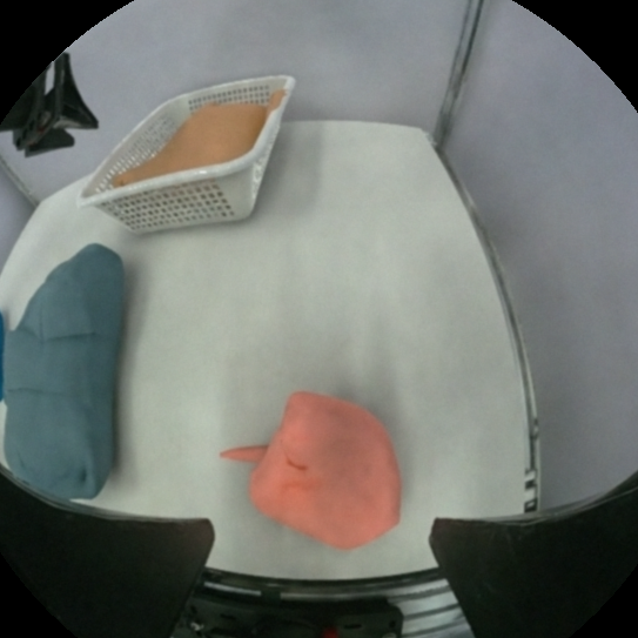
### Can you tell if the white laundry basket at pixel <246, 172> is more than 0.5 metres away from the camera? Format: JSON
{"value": false}

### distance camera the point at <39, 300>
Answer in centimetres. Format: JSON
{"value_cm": 16.9}

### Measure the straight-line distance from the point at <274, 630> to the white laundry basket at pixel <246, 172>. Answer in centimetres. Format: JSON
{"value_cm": 41.2}

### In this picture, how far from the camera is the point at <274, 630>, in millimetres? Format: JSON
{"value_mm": 100}

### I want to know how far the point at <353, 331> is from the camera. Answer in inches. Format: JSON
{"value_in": 9.9}

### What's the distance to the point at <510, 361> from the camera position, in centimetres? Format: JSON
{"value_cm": 23.4}

